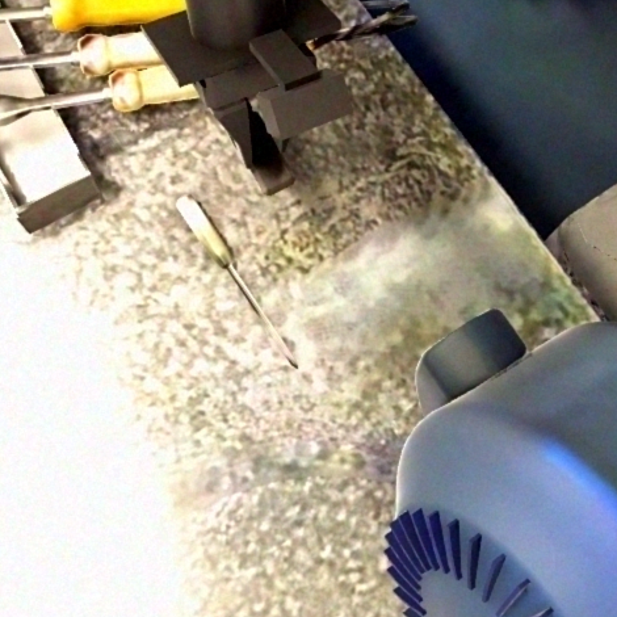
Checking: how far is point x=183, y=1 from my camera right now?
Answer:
That's 0.729 metres.
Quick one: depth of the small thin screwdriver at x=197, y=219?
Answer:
0.708 metres or so.
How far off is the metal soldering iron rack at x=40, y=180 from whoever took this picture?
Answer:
0.724 metres from the camera.
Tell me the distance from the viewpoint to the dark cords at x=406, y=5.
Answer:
I'd estimate 0.727 metres.
